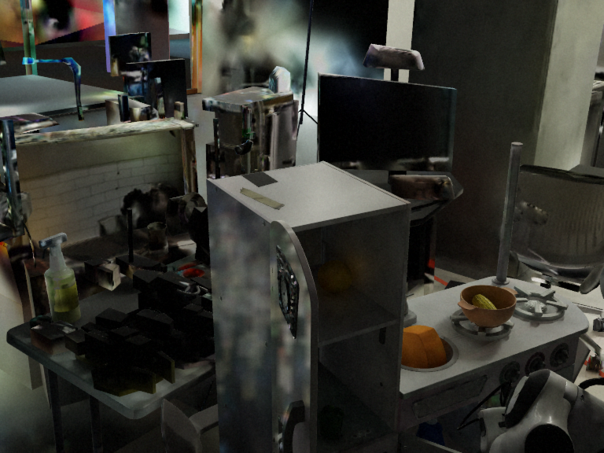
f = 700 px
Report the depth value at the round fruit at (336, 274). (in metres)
~1.33 meters
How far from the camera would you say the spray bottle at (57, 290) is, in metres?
~2.06 meters
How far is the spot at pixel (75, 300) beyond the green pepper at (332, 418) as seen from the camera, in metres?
~0.80 meters
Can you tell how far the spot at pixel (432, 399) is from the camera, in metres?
~1.37 meters
